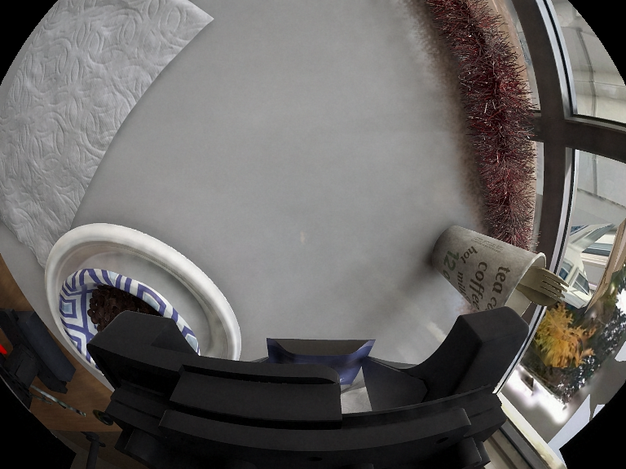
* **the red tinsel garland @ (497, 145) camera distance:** 19.2 centimetres
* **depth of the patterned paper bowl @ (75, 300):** 13.3 centimetres
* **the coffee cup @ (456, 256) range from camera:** 21.3 centimetres
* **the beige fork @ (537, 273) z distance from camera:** 15.8 centimetres
